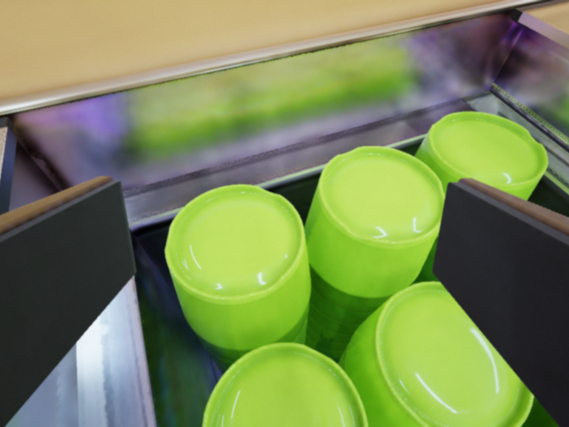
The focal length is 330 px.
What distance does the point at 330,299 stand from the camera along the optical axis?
29.2 centimetres

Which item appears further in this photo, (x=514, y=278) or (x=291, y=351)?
(x=291, y=351)

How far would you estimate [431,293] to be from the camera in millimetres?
226

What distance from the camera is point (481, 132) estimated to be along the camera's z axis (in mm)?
283

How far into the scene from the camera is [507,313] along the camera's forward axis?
6.4 centimetres

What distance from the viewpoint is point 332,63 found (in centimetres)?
26.3

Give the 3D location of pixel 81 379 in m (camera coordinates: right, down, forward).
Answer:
(-0.118, 0.097, 0.192)

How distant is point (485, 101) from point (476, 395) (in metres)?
0.307

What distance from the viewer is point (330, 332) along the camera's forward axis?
36.0 centimetres

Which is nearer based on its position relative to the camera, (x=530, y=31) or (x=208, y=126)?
(x=208, y=126)

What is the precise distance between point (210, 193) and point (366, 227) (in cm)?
11.6

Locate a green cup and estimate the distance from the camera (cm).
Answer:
[265,274], 20.5 cm

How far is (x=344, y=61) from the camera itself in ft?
0.874

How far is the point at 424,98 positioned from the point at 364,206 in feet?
0.594

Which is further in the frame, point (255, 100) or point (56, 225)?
point (255, 100)

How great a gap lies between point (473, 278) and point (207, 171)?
0.822ft

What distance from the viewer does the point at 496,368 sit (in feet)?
0.637

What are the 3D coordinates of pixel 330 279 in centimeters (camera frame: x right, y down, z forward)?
(3.7, 5.4, 26.6)
